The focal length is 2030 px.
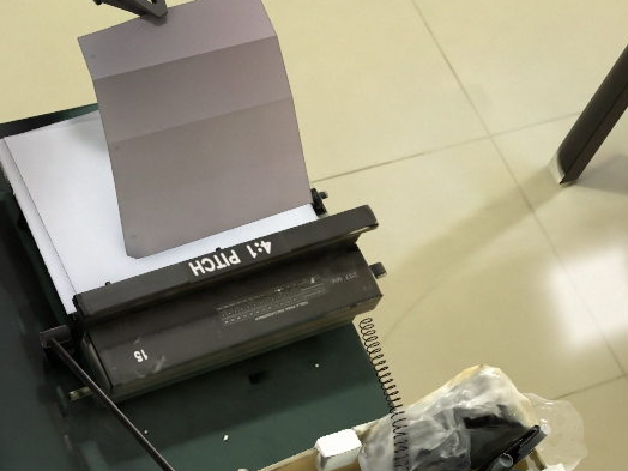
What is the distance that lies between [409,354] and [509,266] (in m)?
0.280

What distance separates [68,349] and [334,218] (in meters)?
0.343

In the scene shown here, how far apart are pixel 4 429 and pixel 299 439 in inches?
13.42

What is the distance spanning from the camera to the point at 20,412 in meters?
2.236

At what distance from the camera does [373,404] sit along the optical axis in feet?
7.837

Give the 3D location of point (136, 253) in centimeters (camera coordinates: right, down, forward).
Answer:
(-20.1, 2.0, 229.0)

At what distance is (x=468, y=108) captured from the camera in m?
3.647

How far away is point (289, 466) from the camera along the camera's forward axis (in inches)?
78.85

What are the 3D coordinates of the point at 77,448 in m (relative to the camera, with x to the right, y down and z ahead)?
(-0.260, 0.235, 2.235)

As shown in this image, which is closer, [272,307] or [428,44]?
[272,307]

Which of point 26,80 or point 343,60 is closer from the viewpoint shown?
point 26,80

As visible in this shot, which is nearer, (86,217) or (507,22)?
(86,217)

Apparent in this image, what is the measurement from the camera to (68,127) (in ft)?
7.733

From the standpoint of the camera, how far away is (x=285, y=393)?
235.8 cm

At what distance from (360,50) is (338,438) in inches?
66.91

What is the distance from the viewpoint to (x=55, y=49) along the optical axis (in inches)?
134.63

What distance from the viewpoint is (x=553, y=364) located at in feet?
11.197
